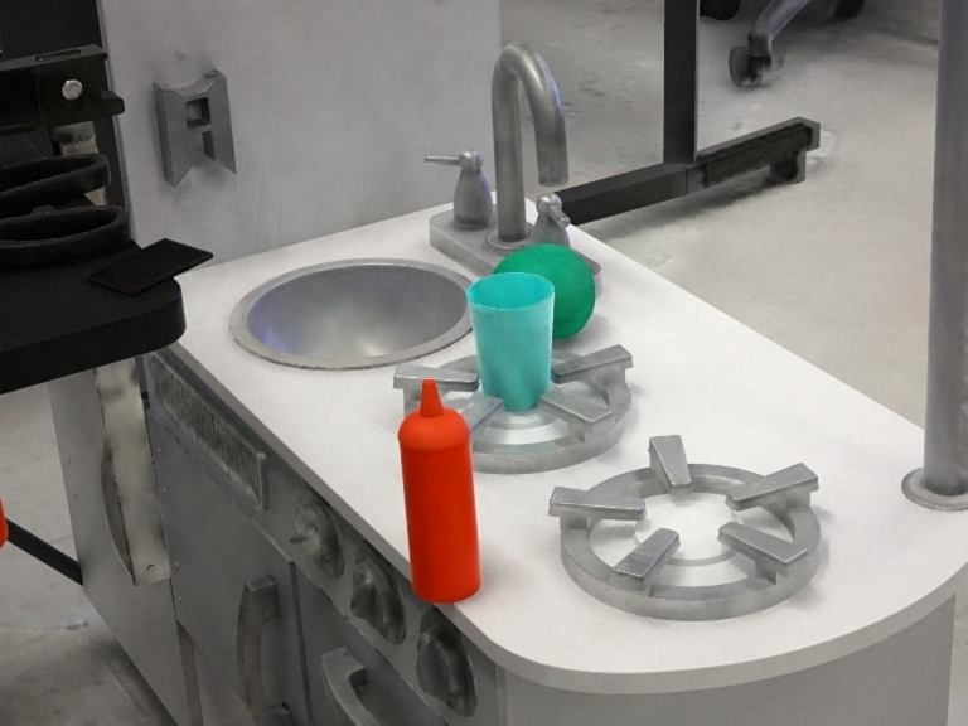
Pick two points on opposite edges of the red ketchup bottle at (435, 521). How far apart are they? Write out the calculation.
True size ≈ 3.4 cm
Endpoints: (407, 524), (476, 518)
Size in the image = √((476 − 407)² + (524 − 518)²) = 69 px
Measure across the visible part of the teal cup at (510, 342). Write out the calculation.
True size ≈ 8.0 cm
Endpoints: (510, 272), (510, 412)
Size in the image = 412 − 272 = 140 px
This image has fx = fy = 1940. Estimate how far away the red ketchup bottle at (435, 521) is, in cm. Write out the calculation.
Distance from the camera = focal length × true size ÷ size in the image = 1940 × 3.4 ÷ 69 = 95.6 cm
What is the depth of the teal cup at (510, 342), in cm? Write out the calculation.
Distance from the camera = focal length × true size ÷ size in the image = 1940 × 8.0 ÷ 140 = 110.9 cm
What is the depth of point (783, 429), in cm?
108.9
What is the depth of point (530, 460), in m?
1.06
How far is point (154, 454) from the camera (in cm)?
136.3
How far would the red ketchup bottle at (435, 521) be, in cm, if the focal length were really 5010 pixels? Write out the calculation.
Distance from the camera = focal length × true size ÷ size in the image = 5010 × 3.4 ÷ 69 = 246.9 cm
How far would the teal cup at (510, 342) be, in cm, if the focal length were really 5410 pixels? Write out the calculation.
Distance from the camera = focal length × true size ÷ size in the image = 5410 × 8.0 ÷ 140 = 309.1 cm
